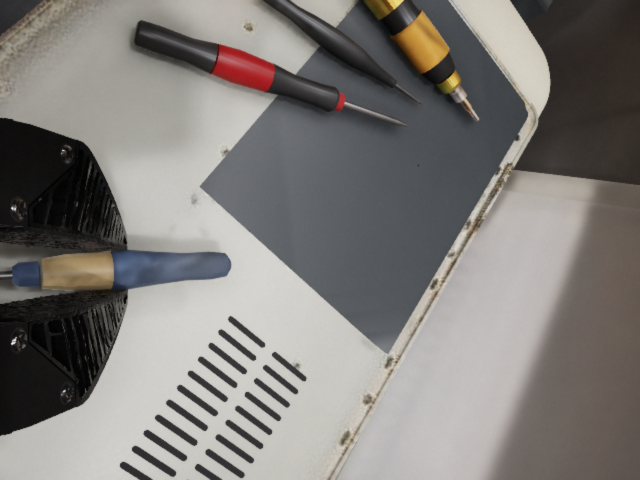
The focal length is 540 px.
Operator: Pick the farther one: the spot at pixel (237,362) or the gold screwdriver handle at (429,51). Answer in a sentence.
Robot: Comparing how far the spot at pixel (237,362) and the gold screwdriver handle at (429,51) are from the camera, the farther is the gold screwdriver handle at (429,51).
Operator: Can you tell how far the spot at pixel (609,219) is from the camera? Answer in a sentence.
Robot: Relative to the camera, the spot at pixel (609,219) sits at a depth of 11.0 in.
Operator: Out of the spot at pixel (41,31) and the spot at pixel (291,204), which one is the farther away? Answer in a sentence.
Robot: Between the spot at pixel (291,204) and the spot at pixel (41,31), the one that lies farther from the camera is the spot at pixel (291,204).
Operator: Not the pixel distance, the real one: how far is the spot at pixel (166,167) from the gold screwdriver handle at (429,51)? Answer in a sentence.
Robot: The 3D distance between the spot at pixel (166,167) and the gold screwdriver handle at (429,51) comes to 5.8 in.
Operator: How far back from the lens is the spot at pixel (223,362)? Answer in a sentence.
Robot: The spot at pixel (223,362) has a depth from the camera of 9.2 in.
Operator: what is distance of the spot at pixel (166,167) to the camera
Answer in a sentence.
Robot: From the lens, the spot at pixel (166,167) is about 9.0 in away.
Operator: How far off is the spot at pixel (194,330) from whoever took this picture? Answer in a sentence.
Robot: Looking through the camera, the spot at pixel (194,330) is about 9.0 in away.
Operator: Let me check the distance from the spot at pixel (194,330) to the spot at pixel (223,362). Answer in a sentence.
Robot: The spot at pixel (194,330) and the spot at pixel (223,362) are 0.8 in apart.
